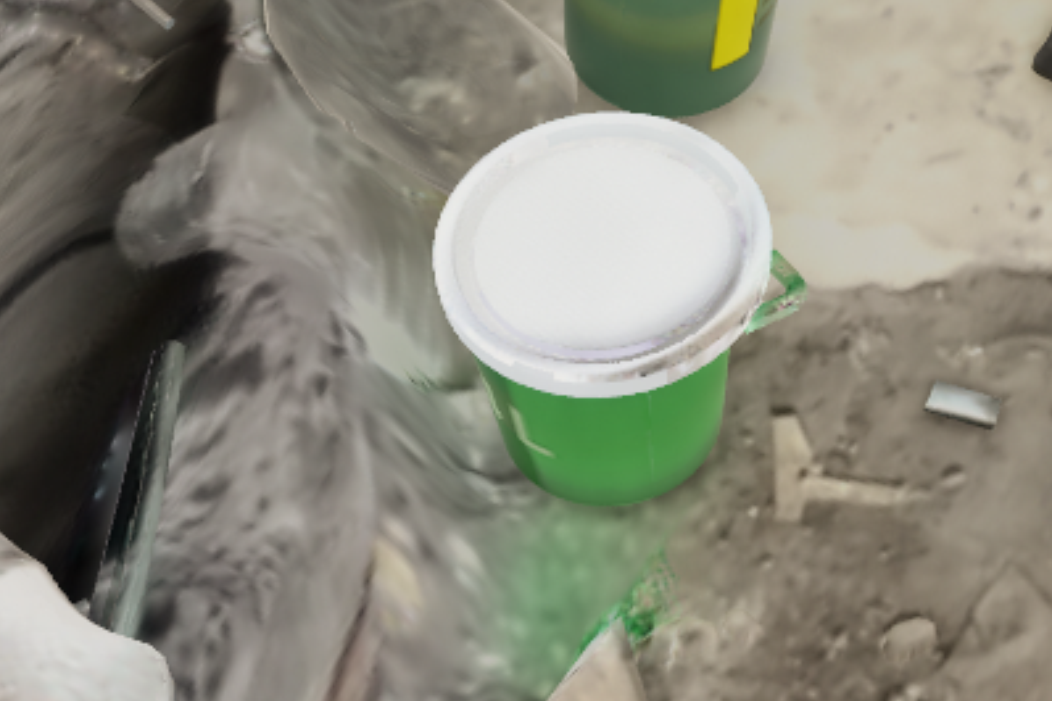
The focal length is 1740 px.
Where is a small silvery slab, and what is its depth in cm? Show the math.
Location: (942, 404)
Edge pixels: (930, 395), (996, 414)
Size in pixels = √((996 - 930)² + (414 - 395)²) = 69 px
Real size ≈ 4.8 cm
Depth = focal length · real size / size in pixels = 1740 · 4.8 / 69 = 121.0 cm
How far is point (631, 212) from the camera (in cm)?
112.2
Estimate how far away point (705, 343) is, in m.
1.06
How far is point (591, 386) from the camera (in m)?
1.06
